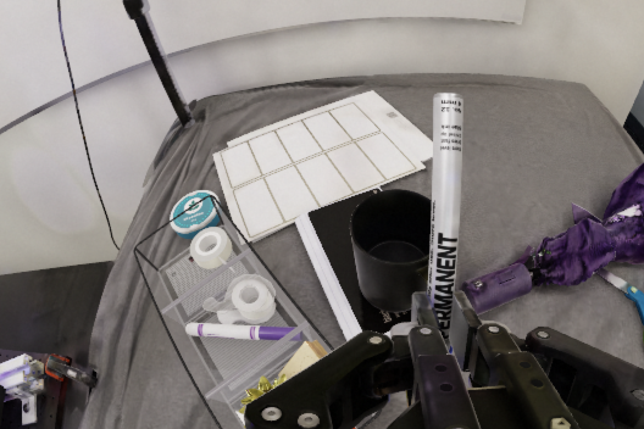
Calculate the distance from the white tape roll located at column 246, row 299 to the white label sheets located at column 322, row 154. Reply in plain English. About 10.4 inches apart.
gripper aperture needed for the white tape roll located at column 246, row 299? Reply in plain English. Probably around 2.0 inches.
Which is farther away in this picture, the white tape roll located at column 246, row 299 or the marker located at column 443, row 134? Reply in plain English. the white tape roll
